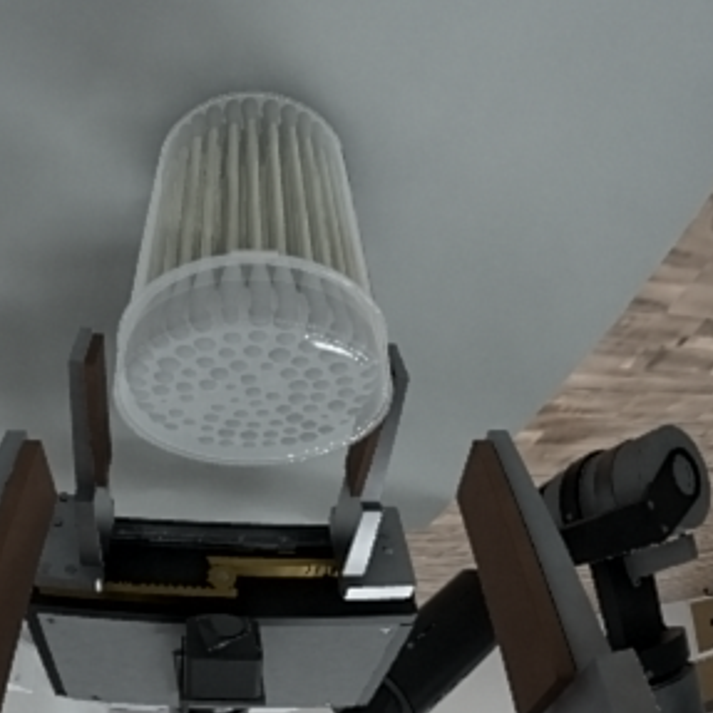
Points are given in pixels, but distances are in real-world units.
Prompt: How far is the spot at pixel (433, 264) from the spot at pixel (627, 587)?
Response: I'd say 13.5 inches.

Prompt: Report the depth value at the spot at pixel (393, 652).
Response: Estimated at 8.8 inches.

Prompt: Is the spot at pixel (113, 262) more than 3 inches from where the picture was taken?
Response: Yes.

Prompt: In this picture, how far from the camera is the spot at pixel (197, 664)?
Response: Around 6.3 inches.

